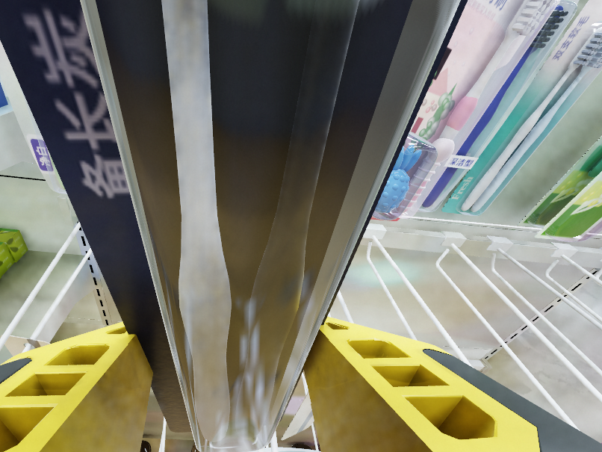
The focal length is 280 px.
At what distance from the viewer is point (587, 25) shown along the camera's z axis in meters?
0.362

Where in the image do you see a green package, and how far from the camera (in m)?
(600,211), 0.429 m

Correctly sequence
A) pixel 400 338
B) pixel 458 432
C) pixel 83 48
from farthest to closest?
pixel 400 338, pixel 458 432, pixel 83 48

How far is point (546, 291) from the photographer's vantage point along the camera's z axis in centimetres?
65.1

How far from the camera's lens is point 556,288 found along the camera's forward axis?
649mm

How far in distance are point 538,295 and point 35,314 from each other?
2.828 feet

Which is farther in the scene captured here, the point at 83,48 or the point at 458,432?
the point at 458,432

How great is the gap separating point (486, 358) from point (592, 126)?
0.537m

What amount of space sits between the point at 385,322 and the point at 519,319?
27.1 centimetres

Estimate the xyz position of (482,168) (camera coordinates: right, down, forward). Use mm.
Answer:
(198, -53, 425)

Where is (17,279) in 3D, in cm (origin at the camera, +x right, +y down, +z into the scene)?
(-42.1, 8.0, 31.4)

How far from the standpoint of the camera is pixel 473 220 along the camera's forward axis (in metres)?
0.521

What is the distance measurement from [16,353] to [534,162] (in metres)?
0.665

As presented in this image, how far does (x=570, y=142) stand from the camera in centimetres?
48.2

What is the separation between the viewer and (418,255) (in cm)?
54.0

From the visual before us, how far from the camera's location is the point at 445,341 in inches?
27.47

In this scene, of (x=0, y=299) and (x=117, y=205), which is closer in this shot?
(x=117, y=205)

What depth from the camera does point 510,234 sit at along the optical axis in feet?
1.813
